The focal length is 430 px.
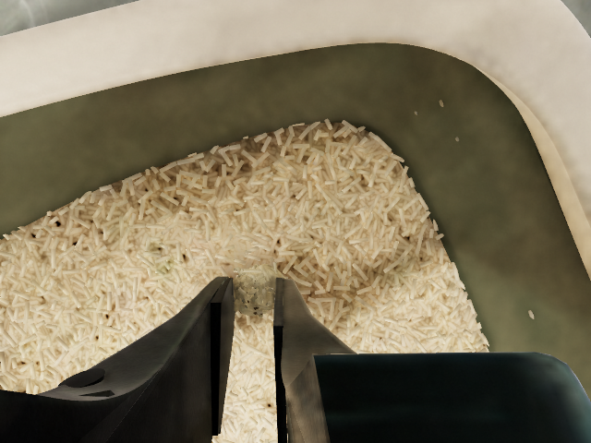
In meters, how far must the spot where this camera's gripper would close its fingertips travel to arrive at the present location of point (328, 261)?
0.037

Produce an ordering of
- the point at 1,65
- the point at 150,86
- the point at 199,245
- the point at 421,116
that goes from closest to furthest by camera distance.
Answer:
the point at 1,65 < the point at 150,86 < the point at 421,116 < the point at 199,245

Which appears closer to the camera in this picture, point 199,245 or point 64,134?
point 64,134

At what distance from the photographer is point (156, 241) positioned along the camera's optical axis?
163mm

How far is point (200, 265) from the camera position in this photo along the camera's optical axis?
0.164m

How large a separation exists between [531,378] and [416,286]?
14.4 centimetres

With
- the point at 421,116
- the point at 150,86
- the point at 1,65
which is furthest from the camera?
the point at 421,116

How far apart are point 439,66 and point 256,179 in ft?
0.243

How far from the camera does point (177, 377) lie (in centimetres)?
8.5

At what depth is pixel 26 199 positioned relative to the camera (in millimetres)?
148

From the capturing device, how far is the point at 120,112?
0.405 feet

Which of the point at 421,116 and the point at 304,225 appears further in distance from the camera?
the point at 304,225

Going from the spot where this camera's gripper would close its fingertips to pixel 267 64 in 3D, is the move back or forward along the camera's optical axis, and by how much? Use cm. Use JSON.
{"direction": "back", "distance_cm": 2.0}

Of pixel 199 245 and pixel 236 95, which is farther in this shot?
pixel 199 245

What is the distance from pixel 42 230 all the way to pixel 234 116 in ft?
0.283

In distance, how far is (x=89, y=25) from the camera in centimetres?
6.9

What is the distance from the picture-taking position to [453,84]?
0.395ft

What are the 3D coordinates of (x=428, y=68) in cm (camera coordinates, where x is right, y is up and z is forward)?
(3.7, 4.3, 12.1)

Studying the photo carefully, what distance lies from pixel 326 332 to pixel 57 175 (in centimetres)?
10.8

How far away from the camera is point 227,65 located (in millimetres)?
117

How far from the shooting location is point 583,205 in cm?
6.3

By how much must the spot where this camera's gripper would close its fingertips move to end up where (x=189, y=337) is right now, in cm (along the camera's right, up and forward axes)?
(-1.0, -0.9, -4.6)

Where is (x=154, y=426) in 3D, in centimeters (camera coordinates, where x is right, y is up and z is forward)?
(-2.3, -3.4, 7.2)

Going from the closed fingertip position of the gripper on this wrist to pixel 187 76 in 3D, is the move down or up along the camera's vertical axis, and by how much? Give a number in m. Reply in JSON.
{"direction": "up", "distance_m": 0.056}

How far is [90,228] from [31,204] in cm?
2.1

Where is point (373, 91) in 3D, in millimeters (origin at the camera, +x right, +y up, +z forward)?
(25, 42, 141)

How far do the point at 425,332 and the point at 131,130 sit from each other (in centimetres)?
13.1
